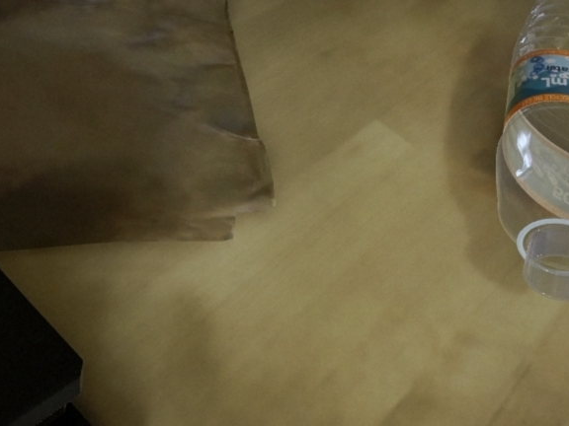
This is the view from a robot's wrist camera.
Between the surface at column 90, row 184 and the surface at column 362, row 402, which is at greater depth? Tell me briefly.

The surface at column 90, row 184, I'd say.

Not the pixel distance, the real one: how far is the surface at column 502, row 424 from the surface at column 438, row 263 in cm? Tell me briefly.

Estimated: 6.6 centimetres.

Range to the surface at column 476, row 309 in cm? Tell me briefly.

The depth is 23.9 centimetres.

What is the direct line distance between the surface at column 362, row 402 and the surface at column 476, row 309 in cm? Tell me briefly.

My estimate is 6.2 centimetres.

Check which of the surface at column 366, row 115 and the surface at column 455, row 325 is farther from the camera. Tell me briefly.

The surface at column 366, row 115 is the farther one.

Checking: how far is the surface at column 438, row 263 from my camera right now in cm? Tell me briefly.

25.0 centimetres.

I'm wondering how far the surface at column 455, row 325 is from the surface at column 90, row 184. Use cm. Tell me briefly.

Estimated: 15.4 centimetres.

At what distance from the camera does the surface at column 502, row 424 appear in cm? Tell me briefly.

Looks like 21.1 centimetres.

